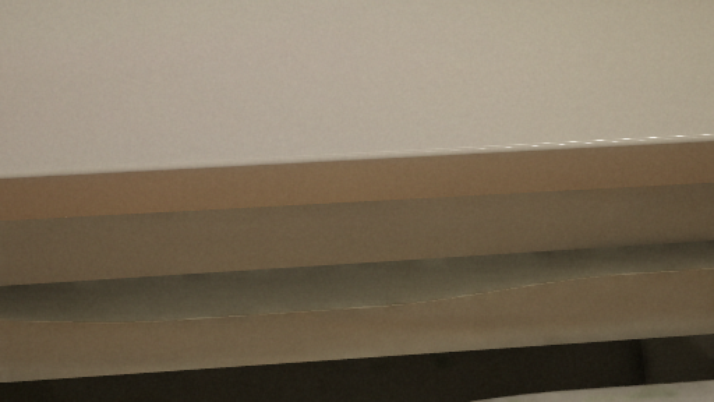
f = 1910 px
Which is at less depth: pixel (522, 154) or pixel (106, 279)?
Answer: pixel (522, 154)
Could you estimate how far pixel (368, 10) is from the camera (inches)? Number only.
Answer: 13.7
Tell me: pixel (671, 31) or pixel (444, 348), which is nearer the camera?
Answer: pixel (671, 31)
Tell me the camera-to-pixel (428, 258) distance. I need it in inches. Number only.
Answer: 20.4
